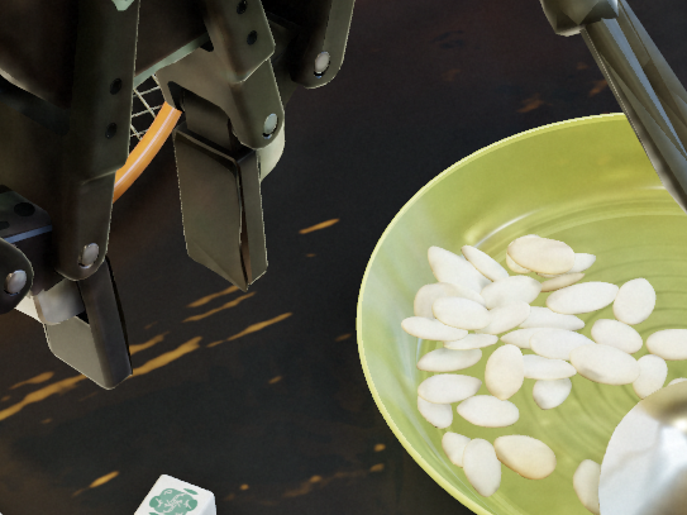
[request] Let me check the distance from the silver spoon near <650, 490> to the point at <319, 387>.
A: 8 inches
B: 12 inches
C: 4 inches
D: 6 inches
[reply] C
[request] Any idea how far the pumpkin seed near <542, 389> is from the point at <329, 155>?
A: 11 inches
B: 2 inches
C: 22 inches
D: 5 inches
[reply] D
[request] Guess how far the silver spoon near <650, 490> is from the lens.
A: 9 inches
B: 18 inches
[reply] B
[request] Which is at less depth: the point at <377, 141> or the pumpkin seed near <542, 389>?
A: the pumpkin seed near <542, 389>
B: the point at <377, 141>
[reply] A
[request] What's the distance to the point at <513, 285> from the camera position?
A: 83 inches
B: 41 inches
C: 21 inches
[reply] C
